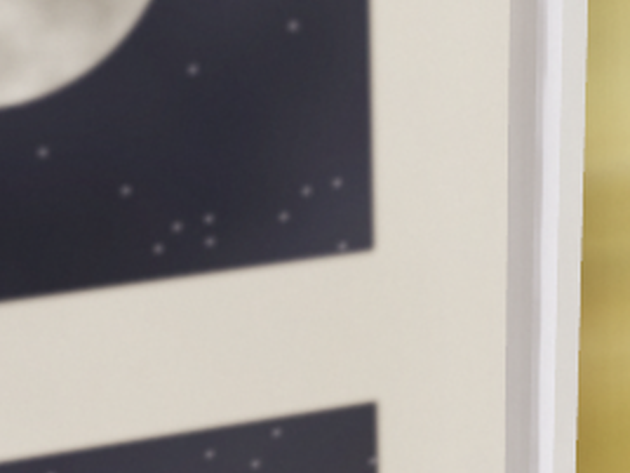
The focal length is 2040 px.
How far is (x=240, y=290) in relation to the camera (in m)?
0.169

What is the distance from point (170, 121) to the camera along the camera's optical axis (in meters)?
0.162

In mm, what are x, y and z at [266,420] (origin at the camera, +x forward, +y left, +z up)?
(174, 4, -16)

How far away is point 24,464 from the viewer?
16.9 cm

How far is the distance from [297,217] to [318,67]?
13mm

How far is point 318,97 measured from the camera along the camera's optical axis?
0.543ft

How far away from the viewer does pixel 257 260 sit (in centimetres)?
16.9

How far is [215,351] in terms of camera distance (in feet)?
0.560

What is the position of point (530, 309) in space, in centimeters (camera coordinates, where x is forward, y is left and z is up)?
(18.1, -1.9, -0.6)

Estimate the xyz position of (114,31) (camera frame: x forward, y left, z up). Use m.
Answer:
(0.159, 0.016, 0.016)

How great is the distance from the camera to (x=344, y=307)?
17.3 centimetres

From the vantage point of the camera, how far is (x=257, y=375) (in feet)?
0.566

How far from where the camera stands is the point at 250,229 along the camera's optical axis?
16.8cm
